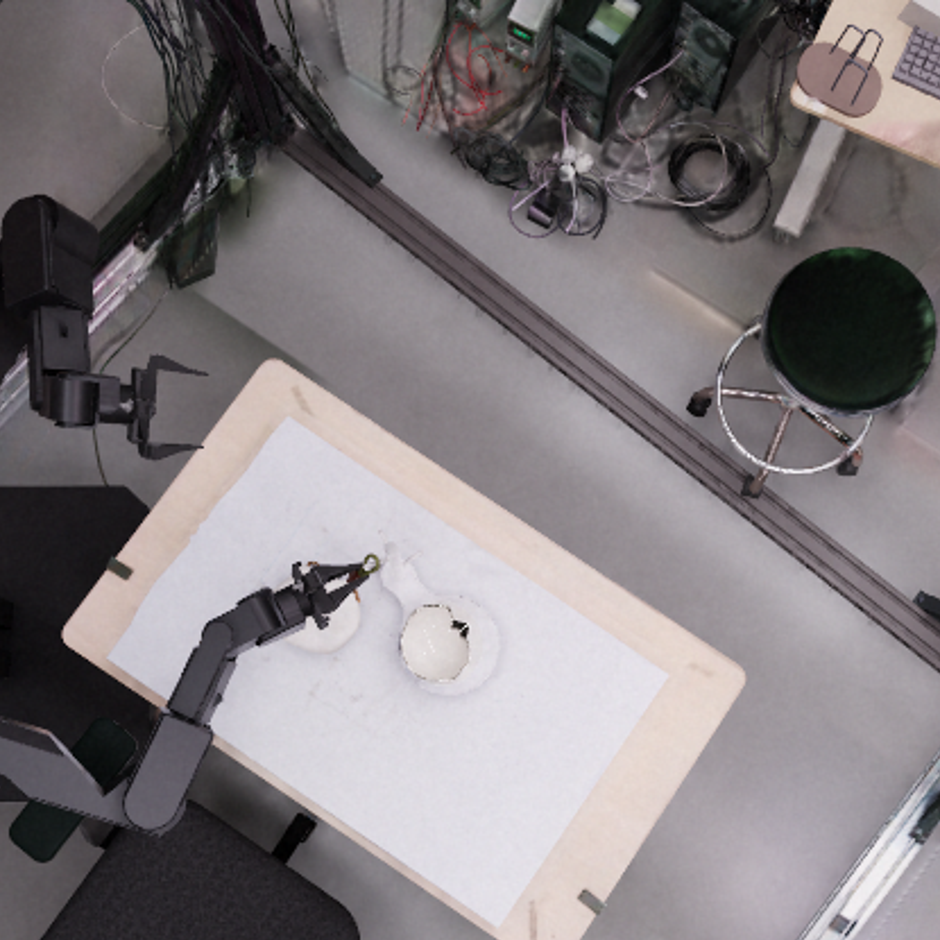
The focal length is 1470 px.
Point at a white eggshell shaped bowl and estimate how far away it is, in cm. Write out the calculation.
Position in the image: (442, 637)
Endpoints: (441, 600), (441, 686)
Apparent size = 686 - 600 = 86 px
True size ≈ 13.7 cm
Depth = focal length × true size / apparent size = 1470 × 13.7 / 86 = 234.2 cm
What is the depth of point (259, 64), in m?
2.98
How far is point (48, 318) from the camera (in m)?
2.07
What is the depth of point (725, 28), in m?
3.03
